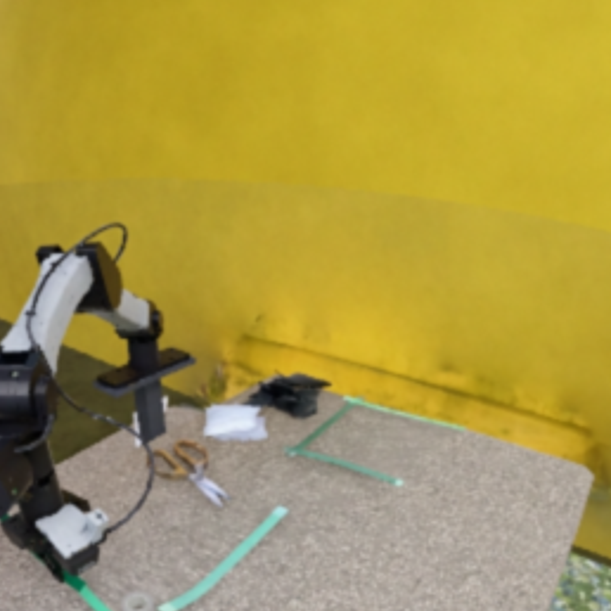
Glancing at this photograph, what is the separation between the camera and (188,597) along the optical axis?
1.933 ft

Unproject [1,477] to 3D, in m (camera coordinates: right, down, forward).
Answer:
(-0.298, 0.155, 0.450)

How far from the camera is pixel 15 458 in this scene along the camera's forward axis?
48.6 cm

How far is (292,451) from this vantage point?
938 mm

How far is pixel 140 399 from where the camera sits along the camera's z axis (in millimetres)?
1065

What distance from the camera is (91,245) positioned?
0.68 meters

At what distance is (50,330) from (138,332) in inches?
15.62

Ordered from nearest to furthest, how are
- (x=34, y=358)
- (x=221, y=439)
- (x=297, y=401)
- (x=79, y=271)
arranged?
(x=34, y=358), (x=79, y=271), (x=221, y=439), (x=297, y=401)

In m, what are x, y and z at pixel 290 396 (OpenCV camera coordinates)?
(-0.032, 0.190, 1.118)

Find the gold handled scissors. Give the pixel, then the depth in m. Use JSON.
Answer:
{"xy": [181, 474], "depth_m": 0.843}

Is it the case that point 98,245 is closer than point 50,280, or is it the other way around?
point 50,280

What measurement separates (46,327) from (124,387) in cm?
43.3

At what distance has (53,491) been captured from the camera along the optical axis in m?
0.55

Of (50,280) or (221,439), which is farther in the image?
(221,439)

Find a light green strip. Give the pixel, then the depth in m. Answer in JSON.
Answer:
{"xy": [280, 512], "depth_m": 0.757}

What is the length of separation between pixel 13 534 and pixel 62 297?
0.29 metres

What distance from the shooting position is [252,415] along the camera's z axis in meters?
1.03

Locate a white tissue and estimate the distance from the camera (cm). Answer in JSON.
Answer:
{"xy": [238, 425], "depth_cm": 99.9}

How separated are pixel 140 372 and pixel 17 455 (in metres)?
0.53

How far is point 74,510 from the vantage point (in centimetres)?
55.0
